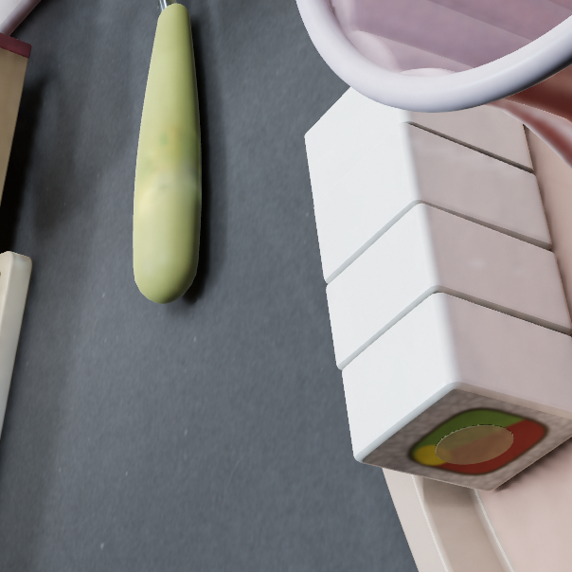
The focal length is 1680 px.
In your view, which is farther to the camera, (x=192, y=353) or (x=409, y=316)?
(x=192, y=353)

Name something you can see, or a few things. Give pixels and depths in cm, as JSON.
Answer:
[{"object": "white sushi slice", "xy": [399, 275], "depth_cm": 34.2}]

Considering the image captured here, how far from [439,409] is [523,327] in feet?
0.09

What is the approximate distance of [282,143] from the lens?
0.48m

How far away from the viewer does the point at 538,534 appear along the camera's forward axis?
345mm

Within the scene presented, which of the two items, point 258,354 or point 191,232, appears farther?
point 191,232

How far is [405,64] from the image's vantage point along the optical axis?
22.4 cm

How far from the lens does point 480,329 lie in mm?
333

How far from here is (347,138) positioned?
374 millimetres

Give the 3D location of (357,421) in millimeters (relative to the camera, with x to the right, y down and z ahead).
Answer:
(15, 28, 342)

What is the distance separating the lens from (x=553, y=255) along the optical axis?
0.36m

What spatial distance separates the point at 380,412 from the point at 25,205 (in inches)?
12.54

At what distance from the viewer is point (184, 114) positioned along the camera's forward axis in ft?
1.68

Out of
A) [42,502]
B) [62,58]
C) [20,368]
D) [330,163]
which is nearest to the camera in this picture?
[330,163]

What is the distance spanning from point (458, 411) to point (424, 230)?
38 millimetres

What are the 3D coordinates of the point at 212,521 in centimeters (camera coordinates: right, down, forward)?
(-2.0, 6.4, 45.7)

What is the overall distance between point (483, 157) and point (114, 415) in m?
0.20

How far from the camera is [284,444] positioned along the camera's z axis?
43.8 cm
